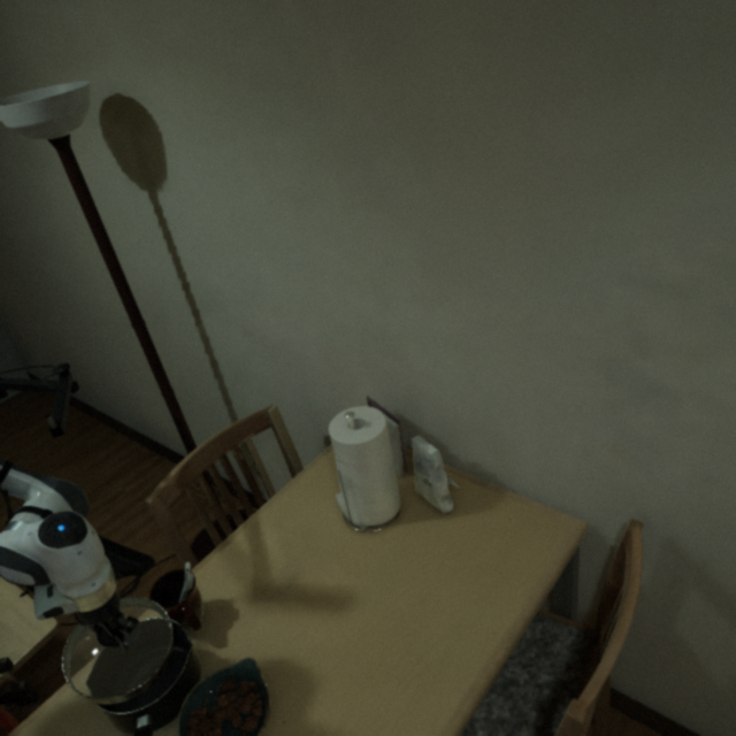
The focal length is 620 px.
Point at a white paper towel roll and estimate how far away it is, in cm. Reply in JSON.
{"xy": [355, 449], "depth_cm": 143.0}
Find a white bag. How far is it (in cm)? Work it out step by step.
Position in the image: (427, 477)
Edge pixels: (411, 442), (450, 512)
Apparent size = √((450 - 411)² + (512 - 442)²) = 80 px
Physical size ≈ 20.8 cm
Depth = focal length · physical size / apparent size = 620 · 20.8 / 80 = 161.2 cm
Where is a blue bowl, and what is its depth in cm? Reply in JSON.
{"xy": [199, 692], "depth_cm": 126.7}
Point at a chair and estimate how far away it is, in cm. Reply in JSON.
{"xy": [173, 478], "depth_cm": 171.5}
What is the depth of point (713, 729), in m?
1.635
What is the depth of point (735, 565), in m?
1.305
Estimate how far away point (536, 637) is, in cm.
161.7
